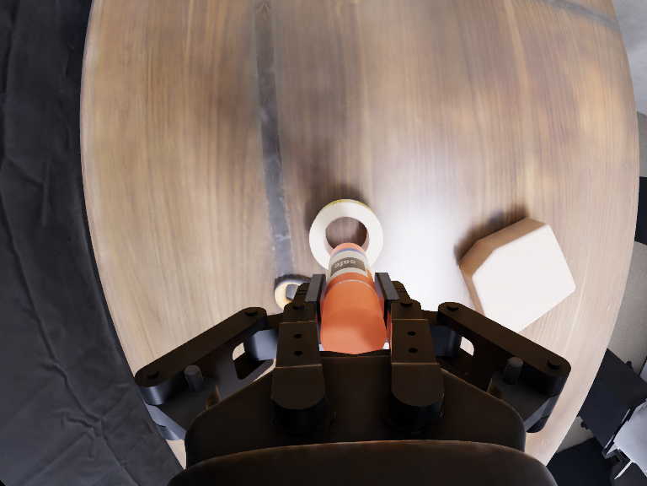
the orange glue stick near (355, 263) depth value:
6.4 inches
the white tape roll near (361, 212) depth value:
9.5 inches
the light pink beige block near (509, 286) depth value:
9.3 inches
the spot at pixel (430, 285) depth value:
11.1 inches
